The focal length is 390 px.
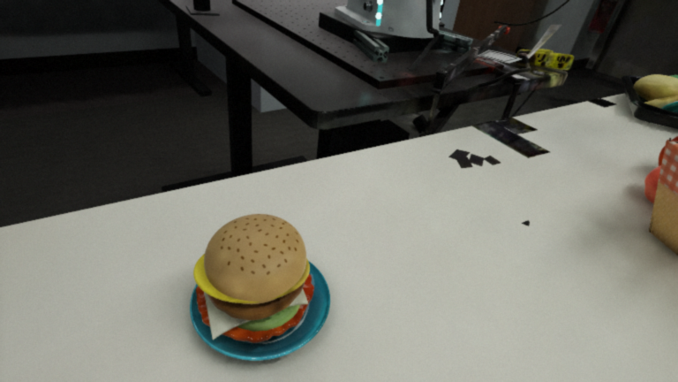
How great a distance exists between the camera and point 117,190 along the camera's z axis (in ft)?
5.313

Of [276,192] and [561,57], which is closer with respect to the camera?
[276,192]

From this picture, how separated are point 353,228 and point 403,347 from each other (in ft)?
0.420

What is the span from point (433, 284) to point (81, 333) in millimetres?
257

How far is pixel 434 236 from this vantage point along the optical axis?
0.376 meters

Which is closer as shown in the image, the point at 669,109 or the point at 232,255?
the point at 232,255

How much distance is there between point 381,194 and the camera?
0.425m

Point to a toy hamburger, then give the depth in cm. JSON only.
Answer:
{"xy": [247, 249], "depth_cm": 23.7}

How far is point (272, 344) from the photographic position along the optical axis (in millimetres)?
260

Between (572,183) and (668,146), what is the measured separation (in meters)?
0.122

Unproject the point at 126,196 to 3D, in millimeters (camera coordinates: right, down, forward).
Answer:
(-864, 23, 1592)

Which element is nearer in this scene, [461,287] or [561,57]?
[461,287]

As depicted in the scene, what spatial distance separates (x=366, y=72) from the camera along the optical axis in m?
0.603

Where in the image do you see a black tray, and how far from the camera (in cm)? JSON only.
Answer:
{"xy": [657, 112], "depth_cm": 67.6}

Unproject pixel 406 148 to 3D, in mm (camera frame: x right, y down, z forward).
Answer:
(90, -56, 521)

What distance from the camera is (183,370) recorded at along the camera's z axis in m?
0.242

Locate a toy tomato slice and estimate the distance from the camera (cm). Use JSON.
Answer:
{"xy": [254, 336], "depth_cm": 24.5}

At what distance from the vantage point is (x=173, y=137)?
6.673ft

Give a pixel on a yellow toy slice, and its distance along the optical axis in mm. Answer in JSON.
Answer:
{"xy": [200, 271], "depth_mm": 247}

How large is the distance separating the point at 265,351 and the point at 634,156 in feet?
1.988

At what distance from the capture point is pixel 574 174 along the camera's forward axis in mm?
511
